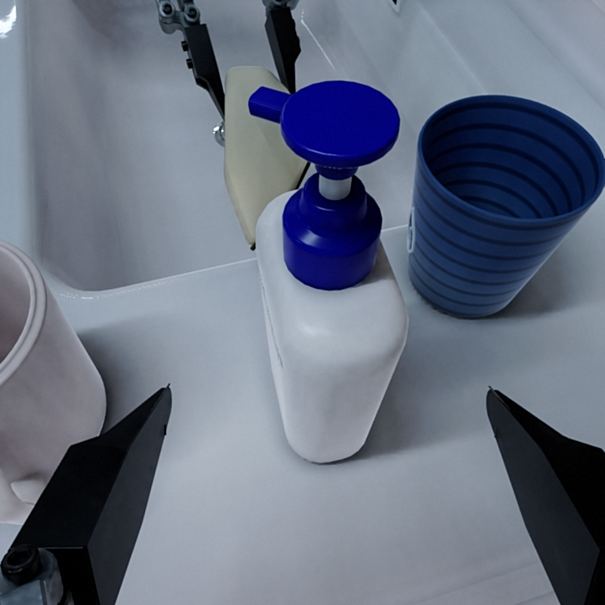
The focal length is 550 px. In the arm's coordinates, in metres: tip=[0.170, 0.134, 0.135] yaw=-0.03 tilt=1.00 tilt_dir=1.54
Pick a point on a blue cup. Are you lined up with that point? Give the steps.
Blue cup: pixel (474, 153)
Spot straight below the gripper: (317, 495)
Error right in the image ≈ 0.083 m
Error up in the image ≈ 0.162 m
Image right, in the arm's axes = (cos(yaw), sin(yaw)) = (cos(-0.03), sin(-0.03)) = (1.000, -0.030)
Image up, in the arm's axes = (-sin(yaw), cos(yaw)) = (0.030, 1.000)
Move = error right · image right + error up · image up = 0.083 · (1.000, -0.030) + 0.162 · (0.030, 1.000) = (0.088, 0.160) m
Goal = tip + move = (0.170, 0.134) + (0.088, 0.160) = (0.258, 0.294) m
Length of the move = √(0.088² + 0.160²) = 0.183 m
Lined up (within 0.02 m)? 0.183 ≥ 0.02, so no
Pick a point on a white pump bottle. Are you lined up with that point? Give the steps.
White pump bottle: pixel (318, 329)
Spot straight below the gripper: (317, 495)
Error right in the image ≈ -0.003 m
Error up in the image ≈ 0.020 m
Image right, in the arm's axes = (cos(yaw), sin(yaw)) = (cos(-0.03), sin(-0.03)) = (1.000, -0.030)
Image up, in the arm's axes = (-sin(yaw), cos(yaw)) = (0.030, 1.000)
Move = error right · image right + error up · image up = -0.003 · (1.000, -0.030) + 0.020 · (0.030, 1.000) = (-0.002, 0.020) m
Goal = tip + move = (0.170, 0.134) + (-0.002, 0.020) = (0.168, 0.154) m
Length of the move = √((-0.002)² + 0.020²) = 0.02010 m
Lined up (within 0.02 m)? 0.02010 ≥ 0.02, so no
